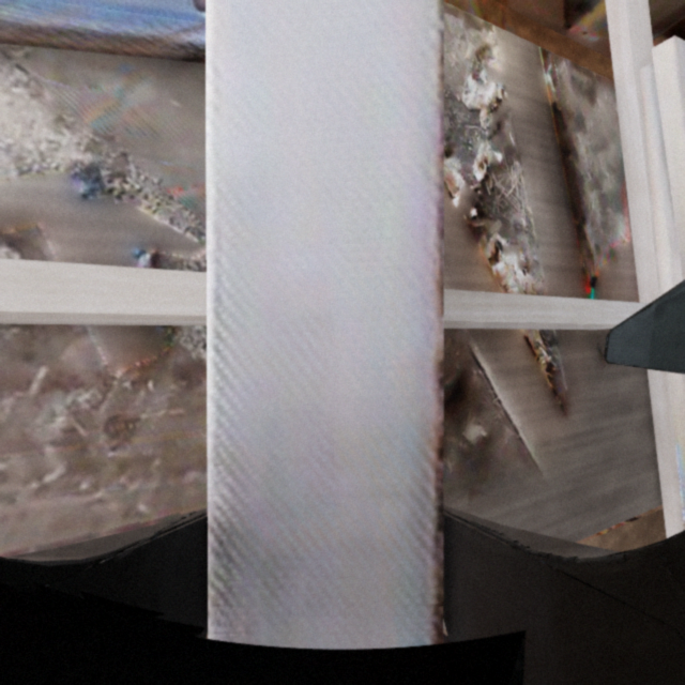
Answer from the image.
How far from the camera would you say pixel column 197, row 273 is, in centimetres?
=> 25.0 cm
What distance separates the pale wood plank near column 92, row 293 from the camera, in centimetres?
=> 22.4 cm
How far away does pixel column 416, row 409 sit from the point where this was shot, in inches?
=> 4.1 in
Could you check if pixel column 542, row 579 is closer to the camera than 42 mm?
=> No
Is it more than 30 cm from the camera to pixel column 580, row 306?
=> Yes
